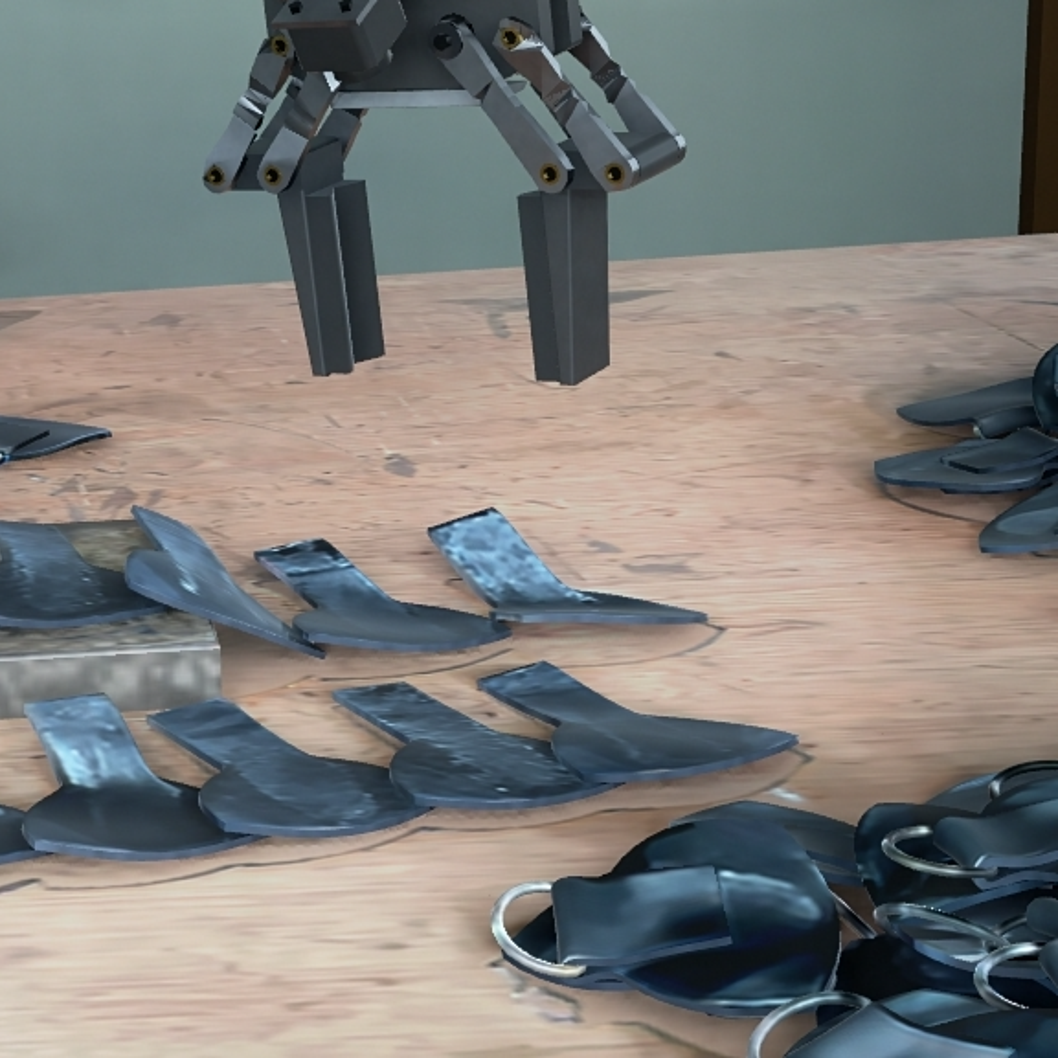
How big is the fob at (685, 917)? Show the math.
True size: about 6.1 cm
Endpoints: (490, 917), (839, 917)
Size in the image = 839 - 490 = 349 px
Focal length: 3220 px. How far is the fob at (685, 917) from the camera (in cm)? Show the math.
Distance = focal length * true size / size in the image = 3220 * 6.1 / 349 = 56.3 cm
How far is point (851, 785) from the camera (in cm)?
67.0
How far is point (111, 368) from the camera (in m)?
1.069
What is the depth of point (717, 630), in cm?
77.4
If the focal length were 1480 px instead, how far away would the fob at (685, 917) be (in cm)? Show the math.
Distance = focal length * true size / size in the image = 1480 * 6.1 / 349 = 25.9 cm
